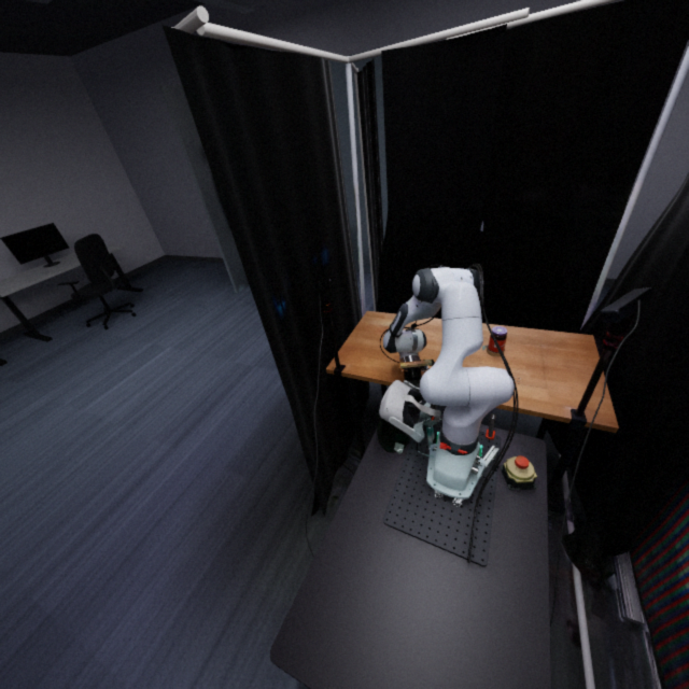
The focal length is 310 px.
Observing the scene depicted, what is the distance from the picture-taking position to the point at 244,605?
1.566 m

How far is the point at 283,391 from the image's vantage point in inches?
109.44

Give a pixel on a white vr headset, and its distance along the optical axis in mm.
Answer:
(395, 398), 1110 mm

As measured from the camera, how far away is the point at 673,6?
105.1 centimetres

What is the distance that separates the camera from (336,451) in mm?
2021

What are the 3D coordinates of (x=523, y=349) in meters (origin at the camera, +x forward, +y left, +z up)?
(1.540, -0.879, -0.024)

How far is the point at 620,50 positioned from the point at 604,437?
62.37 inches

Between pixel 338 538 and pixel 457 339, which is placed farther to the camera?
pixel 338 538

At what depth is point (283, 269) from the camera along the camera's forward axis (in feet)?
4.028

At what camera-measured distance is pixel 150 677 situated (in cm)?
139.8

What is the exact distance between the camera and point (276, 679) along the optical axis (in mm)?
1342

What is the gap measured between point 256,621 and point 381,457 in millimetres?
1116

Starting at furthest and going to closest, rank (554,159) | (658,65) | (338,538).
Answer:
(554,159) > (658,65) > (338,538)

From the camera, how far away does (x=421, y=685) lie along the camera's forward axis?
2.322 ft

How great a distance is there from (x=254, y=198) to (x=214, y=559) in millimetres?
1878

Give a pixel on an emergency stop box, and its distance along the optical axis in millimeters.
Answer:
[524, 479], 992 millimeters

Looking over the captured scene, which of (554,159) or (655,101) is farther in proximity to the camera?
(554,159)

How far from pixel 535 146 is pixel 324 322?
49.92 inches

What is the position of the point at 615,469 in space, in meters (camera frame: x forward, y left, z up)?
(1.417, -1.222, -0.566)
